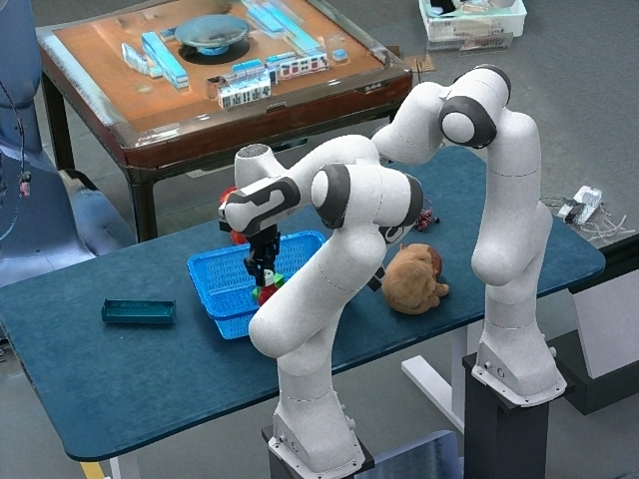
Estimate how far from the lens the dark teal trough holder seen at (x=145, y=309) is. ~3.34 m
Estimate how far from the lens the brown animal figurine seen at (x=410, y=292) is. ~3.24 m
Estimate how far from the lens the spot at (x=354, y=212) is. ~2.50 m
